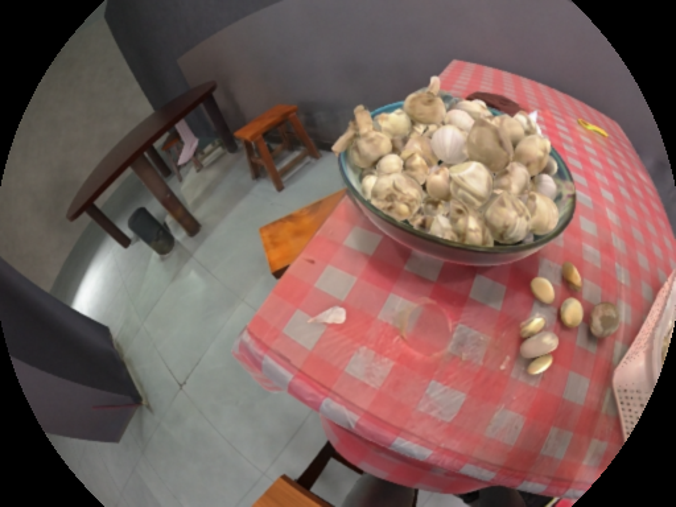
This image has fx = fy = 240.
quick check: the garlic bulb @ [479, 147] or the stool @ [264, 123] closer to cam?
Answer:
garlic bulb
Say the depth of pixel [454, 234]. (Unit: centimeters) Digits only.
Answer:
16.6
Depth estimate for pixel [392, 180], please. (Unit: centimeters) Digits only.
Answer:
18.4
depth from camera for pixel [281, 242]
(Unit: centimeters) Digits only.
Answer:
68.9
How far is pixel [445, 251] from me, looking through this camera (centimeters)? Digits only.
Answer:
16.1
